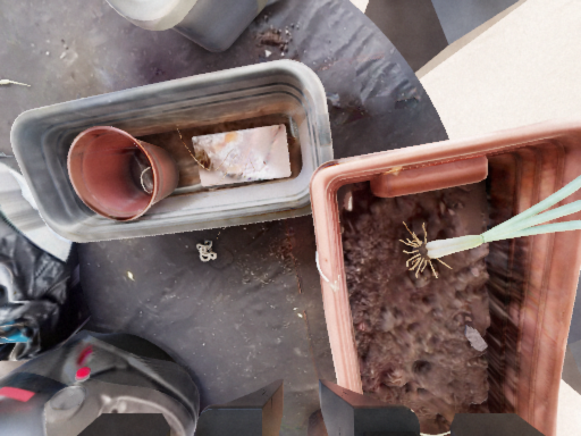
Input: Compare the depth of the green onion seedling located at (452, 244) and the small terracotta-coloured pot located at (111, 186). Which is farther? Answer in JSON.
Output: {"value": "small terracotta-coloured pot"}
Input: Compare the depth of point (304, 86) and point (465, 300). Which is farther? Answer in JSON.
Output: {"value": "point (465, 300)"}
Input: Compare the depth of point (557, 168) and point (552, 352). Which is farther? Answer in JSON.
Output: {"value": "point (552, 352)"}
